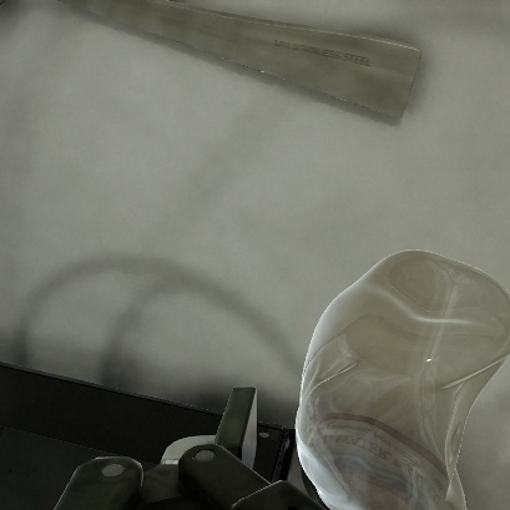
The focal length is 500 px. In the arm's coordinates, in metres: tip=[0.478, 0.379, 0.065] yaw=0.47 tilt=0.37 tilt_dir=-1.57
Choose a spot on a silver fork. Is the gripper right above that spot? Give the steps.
Silver fork: at (287, 50)
Spot straight below the gripper: (389, 332)
Error right in the picture ~ -0.043 m
Error up in the picture ~ 0.101 m
Picture right, in the arm's axes = (cos(yaw), sin(yaw)) = (cos(0.47), sin(0.47)) = (0.892, 0.453)
Picture up, in the arm's axes = (-sin(yaw), cos(yaw)) = (-0.453, 0.892)
Move = error right * picture right + error up * picture up = -0.043 * (0.892, 0.453) + 0.101 * (-0.453, 0.892) = (-0.084, 0.071) m
New position = tip + move = (0.478, 0.379) + (-0.084, 0.071) = (0.394, 0.450) m
Length of the move = sqrt((-0.084)**2 + 0.071**2) = 0.110 m
Lined up (within 0.02 m)? 0.110 >= 0.02, so no
